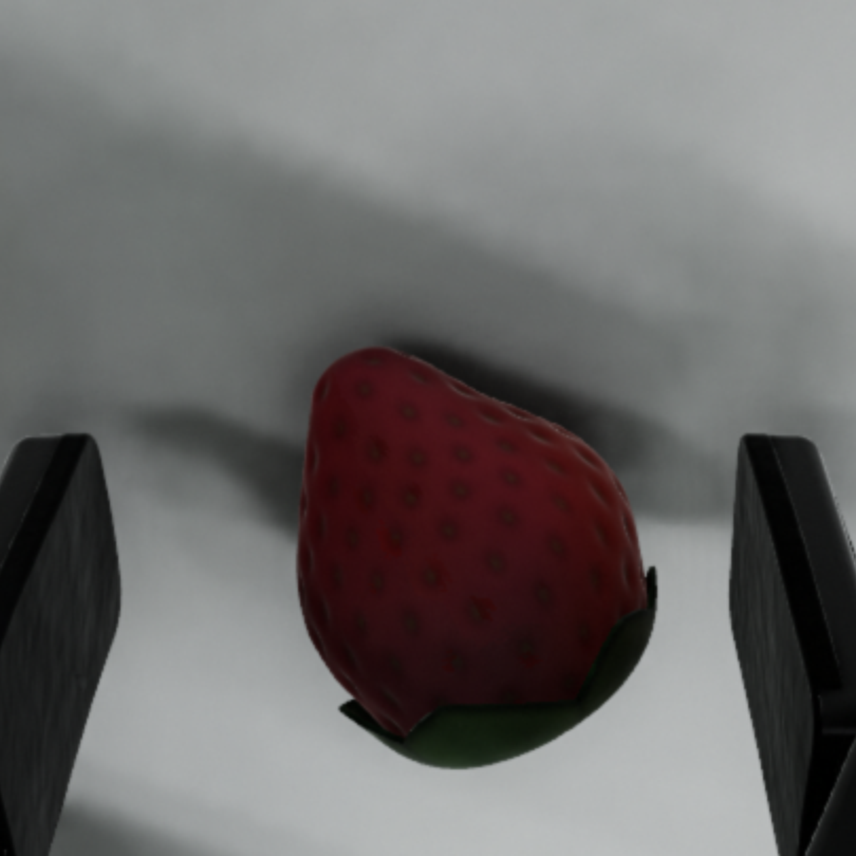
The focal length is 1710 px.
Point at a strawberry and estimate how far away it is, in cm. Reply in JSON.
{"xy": [421, 480], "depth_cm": 14.5}
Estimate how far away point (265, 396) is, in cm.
16.3
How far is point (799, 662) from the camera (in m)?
0.128
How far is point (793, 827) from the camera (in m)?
0.131
